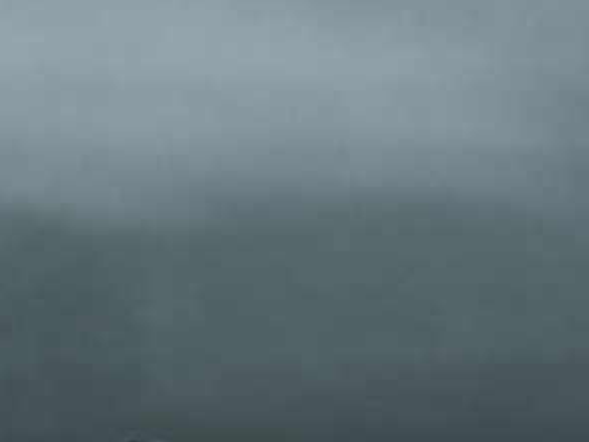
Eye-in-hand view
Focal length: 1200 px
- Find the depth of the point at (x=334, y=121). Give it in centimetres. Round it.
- 23 centimetres.
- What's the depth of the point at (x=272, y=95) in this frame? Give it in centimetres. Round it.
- Depth: 23 centimetres.
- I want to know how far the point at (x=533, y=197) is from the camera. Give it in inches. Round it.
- The camera is 9 inches from the point at (x=533, y=197).
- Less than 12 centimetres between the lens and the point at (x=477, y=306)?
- no
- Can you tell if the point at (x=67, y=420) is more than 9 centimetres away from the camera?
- yes
